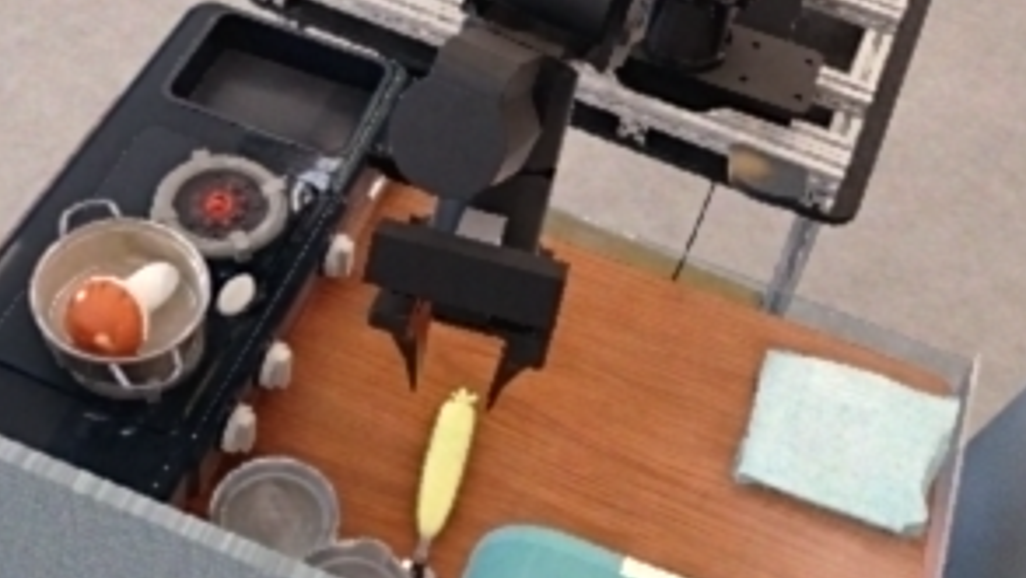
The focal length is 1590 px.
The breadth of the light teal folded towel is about 11 centimetres.
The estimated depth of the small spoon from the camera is 88 centimetres.
